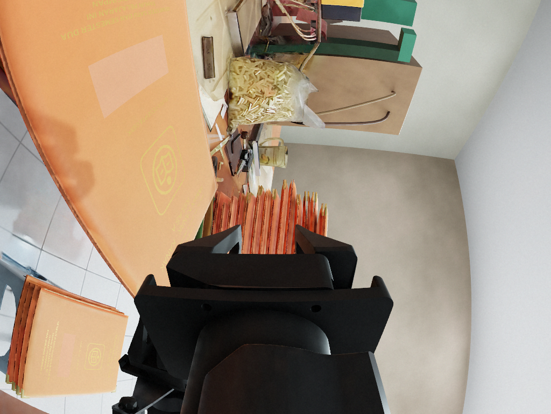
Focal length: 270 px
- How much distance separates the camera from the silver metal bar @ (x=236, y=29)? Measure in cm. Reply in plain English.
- The silver metal bar @ (x=236, y=29) appears at a camera distance of 50.1 cm.
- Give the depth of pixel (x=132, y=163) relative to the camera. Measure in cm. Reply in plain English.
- Pixel (x=132, y=163) sits 20.1 cm from the camera.
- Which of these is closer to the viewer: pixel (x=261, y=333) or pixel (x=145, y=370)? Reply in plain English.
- In the depth comparison of pixel (x=261, y=333) and pixel (x=145, y=370), the closer one is pixel (x=261, y=333).
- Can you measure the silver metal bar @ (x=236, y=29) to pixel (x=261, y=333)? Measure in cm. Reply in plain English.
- The silver metal bar @ (x=236, y=29) and pixel (x=261, y=333) sit about 59.9 cm from each other.
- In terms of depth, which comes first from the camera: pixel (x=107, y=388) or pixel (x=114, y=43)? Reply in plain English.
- In this photo, of pixel (x=107, y=388) and pixel (x=114, y=43), the one closer to the camera is pixel (x=114, y=43).
